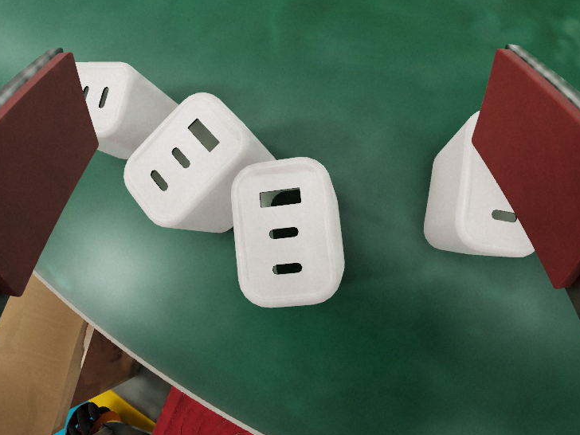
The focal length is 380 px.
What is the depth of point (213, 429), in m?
0.433
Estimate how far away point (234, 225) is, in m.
0.111
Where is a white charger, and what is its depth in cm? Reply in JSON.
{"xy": [175, 177], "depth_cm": 11.8}
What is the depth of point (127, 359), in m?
0.824
